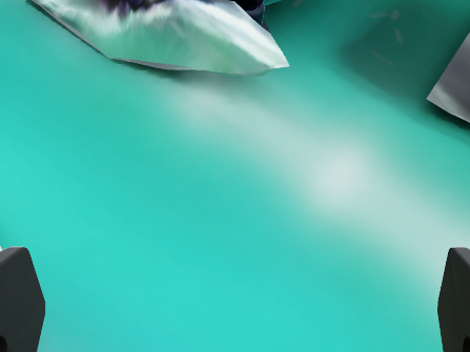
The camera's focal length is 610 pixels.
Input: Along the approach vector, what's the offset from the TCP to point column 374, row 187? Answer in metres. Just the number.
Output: 0.189
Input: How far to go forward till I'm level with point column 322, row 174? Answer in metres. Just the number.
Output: 0.189
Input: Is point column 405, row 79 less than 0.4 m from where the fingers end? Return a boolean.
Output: true
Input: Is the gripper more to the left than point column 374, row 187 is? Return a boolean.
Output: true
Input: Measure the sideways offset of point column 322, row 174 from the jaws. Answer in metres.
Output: 0.027 right
